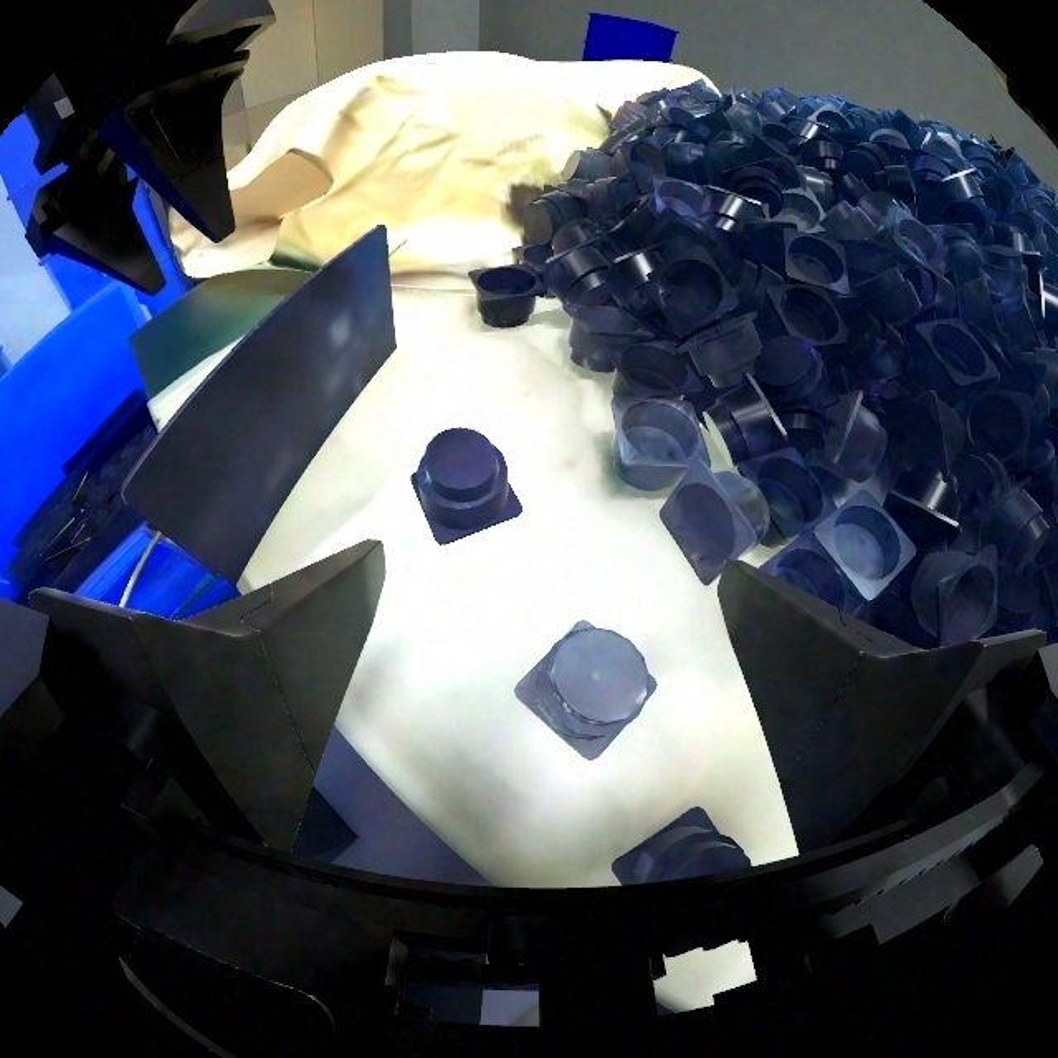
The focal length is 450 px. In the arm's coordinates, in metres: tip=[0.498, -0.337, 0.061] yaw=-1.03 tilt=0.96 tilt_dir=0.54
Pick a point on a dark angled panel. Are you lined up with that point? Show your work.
Dark angled panel: pixel (207, 521)
Going straight down, the gripper lands at: (537, 650)
Gap right in the picture ≈ -0.137 m
Gap up in the picture ≈ 0.028 m
Picture right, in the arm's axes = (cos(yaw), sin(yaw)) = (cos(-1.03), sin(-1.03)) = (0.515, -0.857)
Picture up, in the arm's axes = (-sin(yaw), cos(yaw)) = (0.857, 0.515)
Move = gap right * picture right + gap up * picture up = -0.137 * (0.515, -0.857) + 0.028 * (0.857, 0.515) = (-0.047, 0.132) m
New position = tip + move = (0.498, -0.337) + (-0.047, 0.132) = (0.451, -0.205) m
Length of the move = sqrt((-0.047)^2 + 0.132^2) = 0.140 m
Lined up (within 0.02 m)? 0.140 >= 0.02, so no
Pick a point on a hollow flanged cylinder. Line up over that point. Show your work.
Hollow flanged cylinder: pixel (719, 534)
Going straight down, the gripper lands at: (537, 650)
Gap right in the picture ≈ 0.084 m
Gap up in the picture ≈ 0.055 m
Picture right, in the arm's axes = (cos(yaw), sin(yaw)) = (cos(-1.03), sin(-1.03)) = (0.515, -0.857)
Picture up, in the arm's axes = (-sin(yaw), cos(yaw)) = (0.857, 0.515)
Move = gap right * picture right + gap up * picture up = 0.084 * (0.515, -0.857) + 0.055 * (0.857, 0.515) = (0.090, -0.044) m
New position = tip + move = (0.498, -0.337) + (0.090, -0.044) = (0.588, -0.381) m
Length of the move = sqrt(0.090^2 + (-0.044)^2) = 0.100 m
Lined up already (within 0.02 m)? 0.100 >= 0.02, so no
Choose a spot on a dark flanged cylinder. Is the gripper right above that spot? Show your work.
Dark flanged cylinder: pixel (453, 491)
Going straight down, the gripper lands at: (537, 650)
Gap right in the picture ≈ -0.037 m
Gap up in the picture ≈ 0.056 m
Picture right, in the arm's axes = (cos(yaw), sin(yaw)) = (cos(-1.03), sin(-1.03)) = (0.515, -0.857)
Picture up, in the arm's axes = (-sin(yaw), cos(yaw)) = (0.857, 0.515)
Move = gap right * picture right + gap up * picture up = -0.037 * (0.515, -0.857) + 0.056 * (0.857, 0.515) = (0.029, 0.061) m
New position = tip + move = (0.498, -0.337) + (0.029, 0.061) = (0.527, -0.276) m
Length of the move = sqrt(0.029^2 + 0.061^2) = 0.068 m
Lined up (within 0.02 m)? 0.068 >= 0.02, so no
